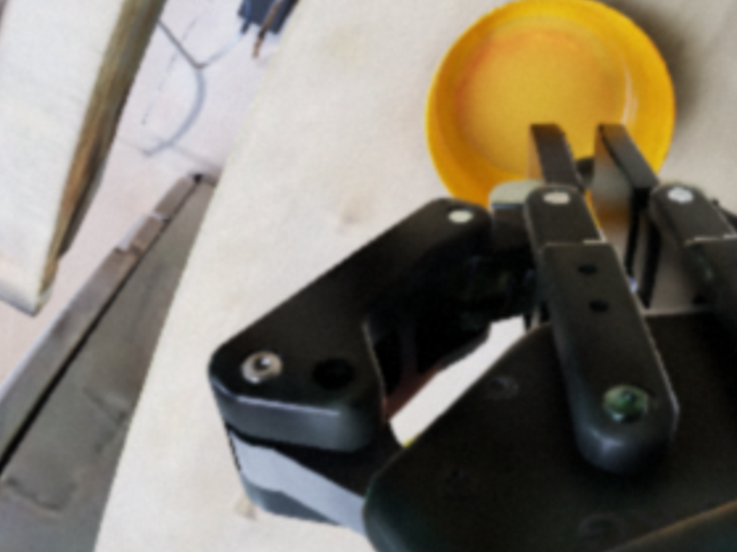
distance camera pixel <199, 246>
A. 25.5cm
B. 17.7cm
A

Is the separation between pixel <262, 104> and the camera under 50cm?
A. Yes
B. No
A

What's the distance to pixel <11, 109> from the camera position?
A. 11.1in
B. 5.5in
A

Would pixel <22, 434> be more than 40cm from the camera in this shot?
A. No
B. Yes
B

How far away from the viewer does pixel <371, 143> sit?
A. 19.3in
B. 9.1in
B

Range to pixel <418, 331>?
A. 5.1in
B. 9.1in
A

